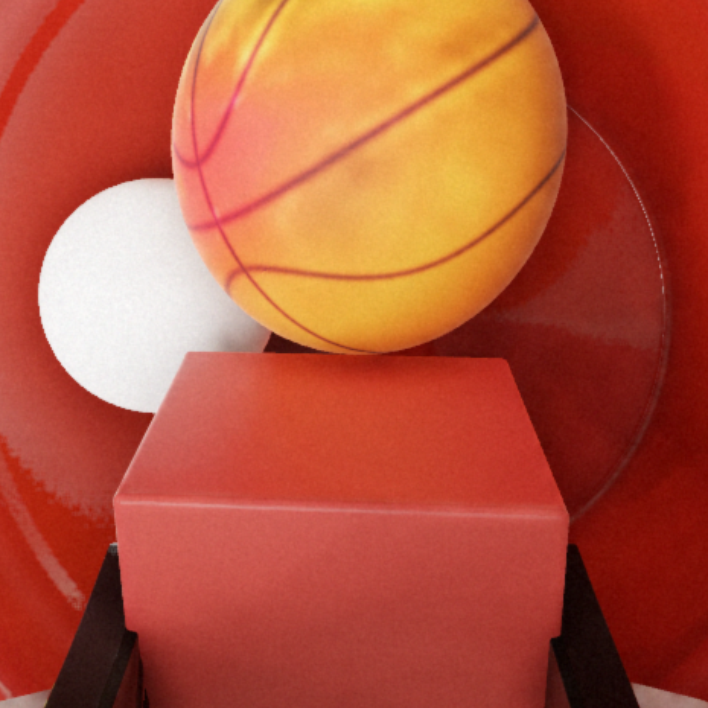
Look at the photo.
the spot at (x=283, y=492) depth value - 11.1 centimeters
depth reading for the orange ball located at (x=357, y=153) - 12.7 centimeters
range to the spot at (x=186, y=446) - 12.1 centimeters
